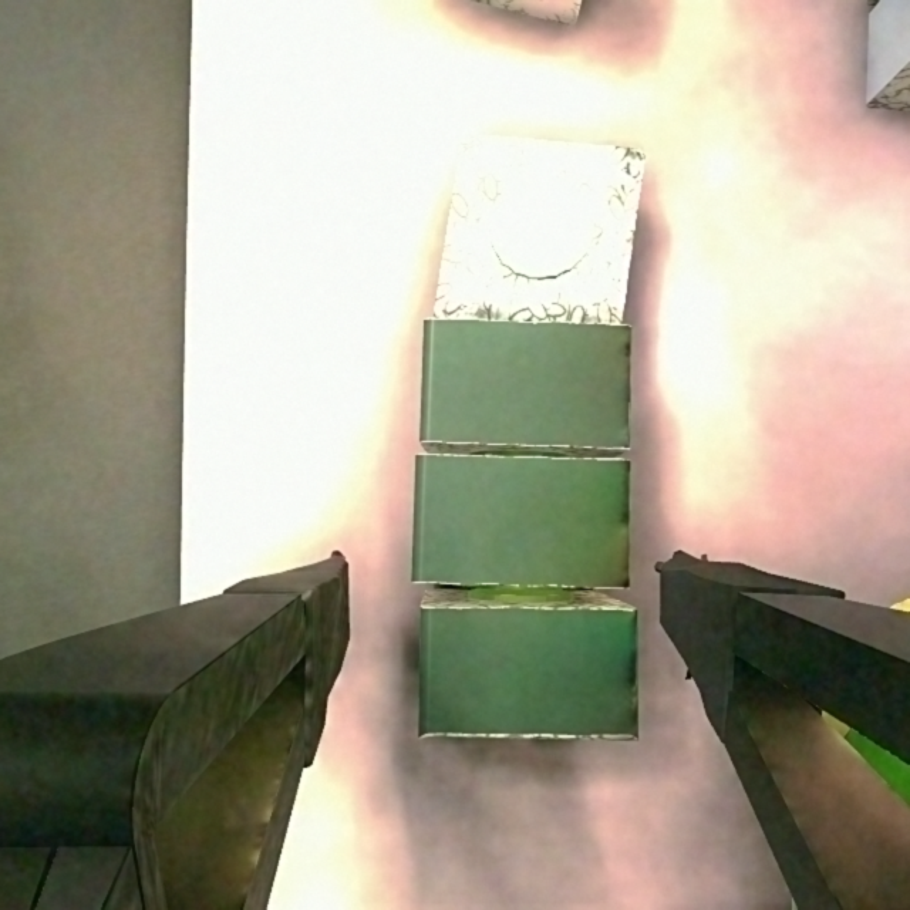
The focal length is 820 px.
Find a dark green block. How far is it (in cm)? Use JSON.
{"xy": [508, 528], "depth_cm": 13.3}
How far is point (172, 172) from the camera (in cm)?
18.2
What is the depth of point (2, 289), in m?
0.18
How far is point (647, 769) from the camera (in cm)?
16.5
